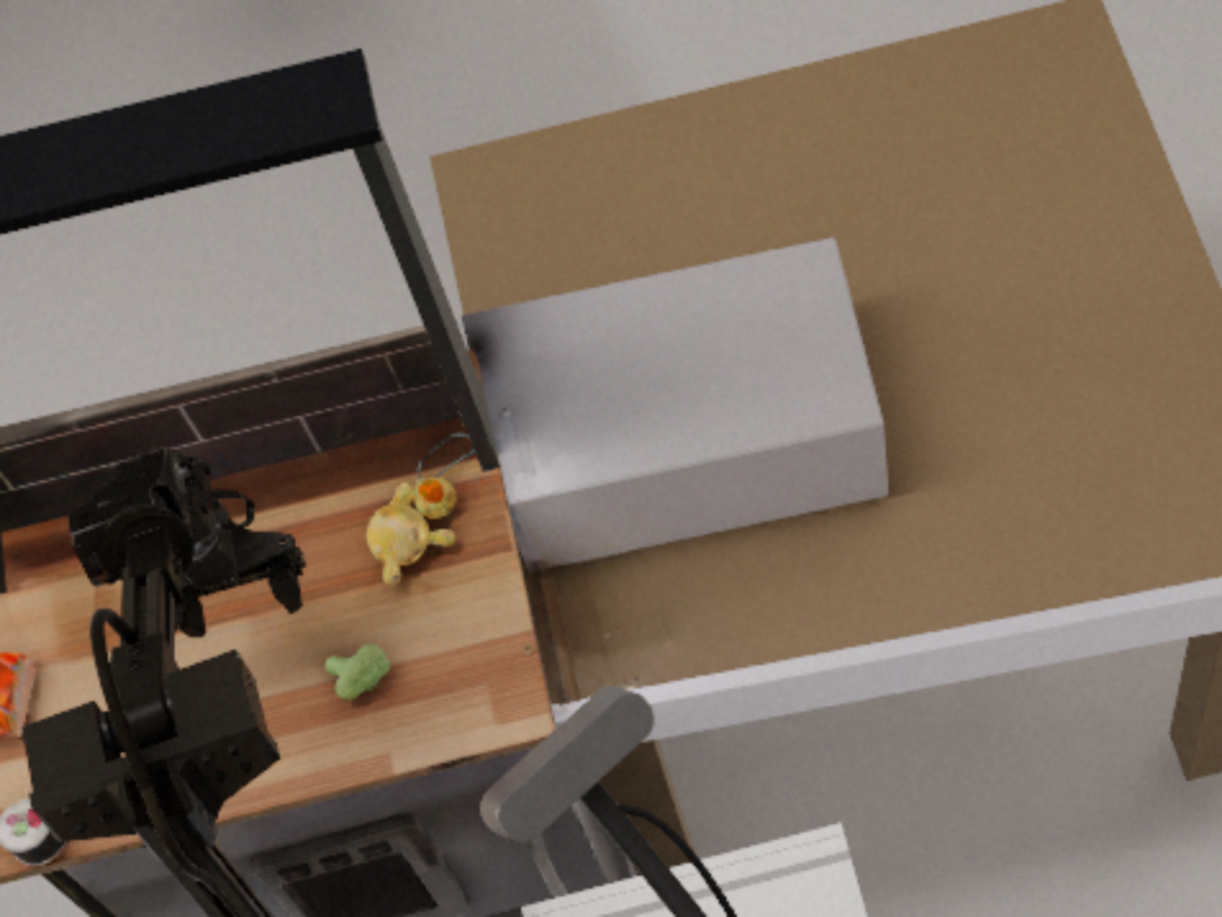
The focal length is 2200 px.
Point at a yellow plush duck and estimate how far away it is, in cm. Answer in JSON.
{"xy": [406, 543], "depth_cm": 143.5}
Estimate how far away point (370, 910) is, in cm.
161.2
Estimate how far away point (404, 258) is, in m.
1.282
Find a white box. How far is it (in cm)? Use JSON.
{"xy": [702, 399], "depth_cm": 152.6}
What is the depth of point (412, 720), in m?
1.411
